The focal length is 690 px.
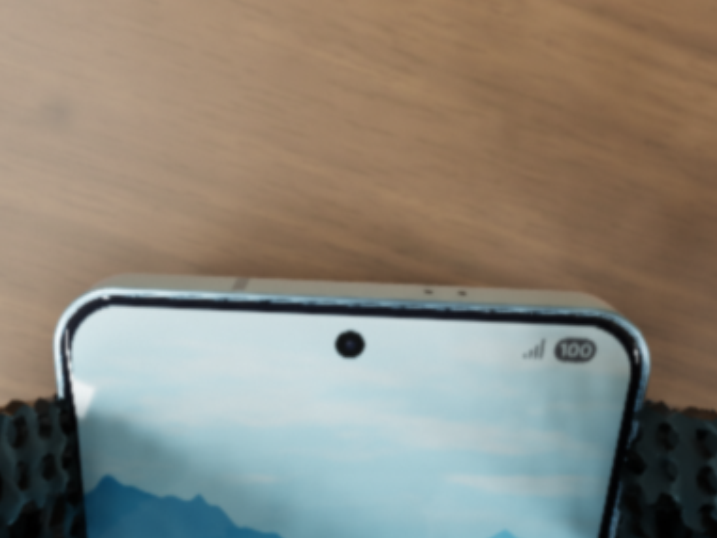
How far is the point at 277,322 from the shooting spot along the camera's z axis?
3.11 inches

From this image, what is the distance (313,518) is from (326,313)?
0.090ft

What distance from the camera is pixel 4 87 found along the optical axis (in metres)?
0.10

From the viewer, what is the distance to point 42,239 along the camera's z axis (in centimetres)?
10.0

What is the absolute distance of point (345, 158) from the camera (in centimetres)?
10.2

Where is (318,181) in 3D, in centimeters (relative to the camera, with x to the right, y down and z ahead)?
(-0.6, -1.2, 10.2)

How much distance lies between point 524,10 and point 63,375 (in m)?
0.08

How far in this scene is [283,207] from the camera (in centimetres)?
10.2

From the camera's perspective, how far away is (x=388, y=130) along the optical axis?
0.10 meters

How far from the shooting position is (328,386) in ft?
0.27

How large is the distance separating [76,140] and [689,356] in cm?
9.9

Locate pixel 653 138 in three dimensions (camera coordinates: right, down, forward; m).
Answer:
(0.042, -0.019, 0.105)

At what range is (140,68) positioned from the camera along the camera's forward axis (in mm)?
97

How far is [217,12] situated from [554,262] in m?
0.06

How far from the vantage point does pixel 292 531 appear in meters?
0.09

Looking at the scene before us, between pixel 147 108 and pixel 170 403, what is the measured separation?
4.3cm

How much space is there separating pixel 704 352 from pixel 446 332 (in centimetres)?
5.5

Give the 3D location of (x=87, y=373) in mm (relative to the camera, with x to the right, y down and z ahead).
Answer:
(-33, 13, 80)
